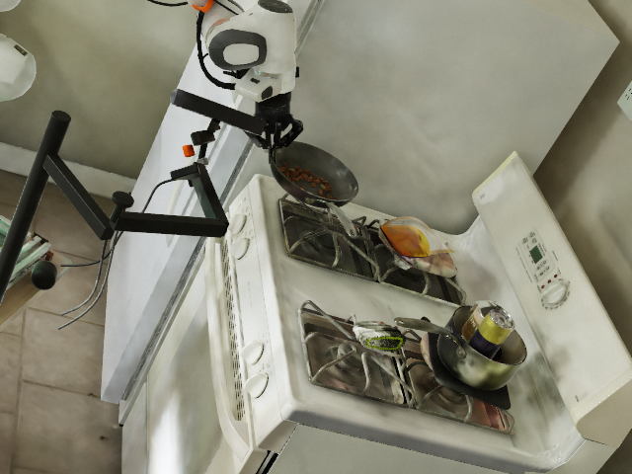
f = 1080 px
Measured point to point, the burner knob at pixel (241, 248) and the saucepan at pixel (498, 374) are 0.63 m apart.
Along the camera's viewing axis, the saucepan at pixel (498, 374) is 2.08 m out.
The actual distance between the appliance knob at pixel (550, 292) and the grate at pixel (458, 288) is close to 0.28 m.
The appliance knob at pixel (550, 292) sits 2.20 m from the camera.
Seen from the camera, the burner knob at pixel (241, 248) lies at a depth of 2.35 m.
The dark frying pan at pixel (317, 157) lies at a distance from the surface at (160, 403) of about 0.72 m.
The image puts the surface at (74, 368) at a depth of 3.09 m.
